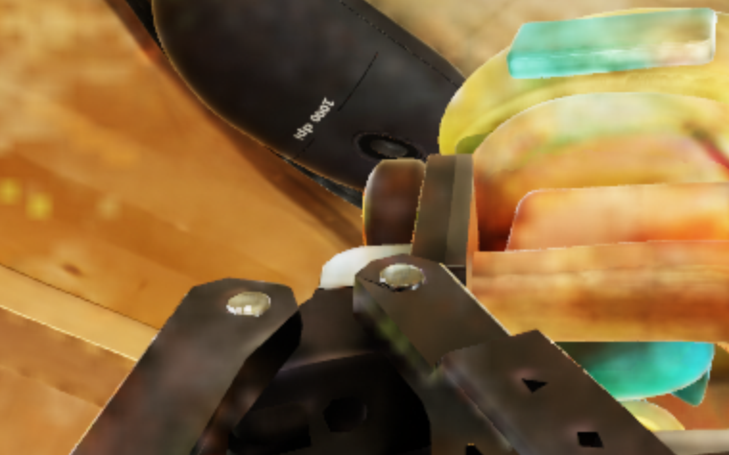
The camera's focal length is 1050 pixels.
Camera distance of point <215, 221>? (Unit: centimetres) 40.4 centimetres
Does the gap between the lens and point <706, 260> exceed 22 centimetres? no
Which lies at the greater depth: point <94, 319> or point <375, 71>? point <94, 319>
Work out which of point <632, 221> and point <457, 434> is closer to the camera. point <457, 434>
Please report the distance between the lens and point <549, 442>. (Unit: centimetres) 8.8 centimetres
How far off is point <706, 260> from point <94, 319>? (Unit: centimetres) 35.1 centimetres
